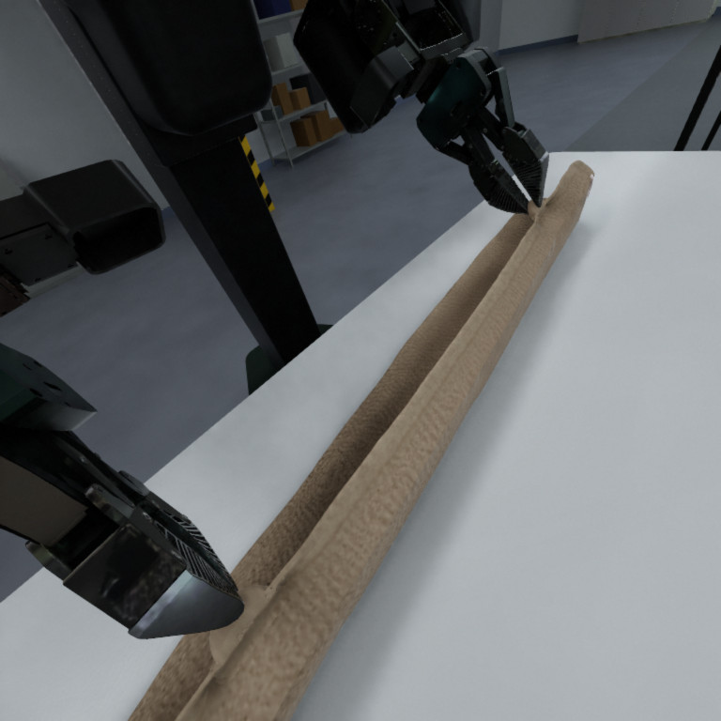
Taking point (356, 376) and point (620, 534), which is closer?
point (620, 534)

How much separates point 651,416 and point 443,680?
249 mm

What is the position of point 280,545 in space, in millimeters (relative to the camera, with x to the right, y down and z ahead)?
(-62, 143, 237)

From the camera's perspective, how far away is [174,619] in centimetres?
12.6

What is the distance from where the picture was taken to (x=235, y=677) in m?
0.153

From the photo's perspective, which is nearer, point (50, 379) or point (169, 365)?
point (50, 379)

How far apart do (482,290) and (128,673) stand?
1.570ft

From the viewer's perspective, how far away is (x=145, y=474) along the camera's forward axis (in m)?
1.292

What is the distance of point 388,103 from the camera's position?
319mm

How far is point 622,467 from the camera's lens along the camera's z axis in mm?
233

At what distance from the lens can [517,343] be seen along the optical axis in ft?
1.101

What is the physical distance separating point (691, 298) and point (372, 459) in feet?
1.270

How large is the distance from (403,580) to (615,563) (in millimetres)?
137

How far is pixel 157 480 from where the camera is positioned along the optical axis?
1.047 feet

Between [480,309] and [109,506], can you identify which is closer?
[109,506]

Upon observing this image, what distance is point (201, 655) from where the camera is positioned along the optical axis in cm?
20.2

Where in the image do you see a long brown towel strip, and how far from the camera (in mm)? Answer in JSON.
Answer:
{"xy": [309, 609], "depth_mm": 168}

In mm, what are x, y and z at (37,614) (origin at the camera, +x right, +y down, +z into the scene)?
(-269, 211, 255)
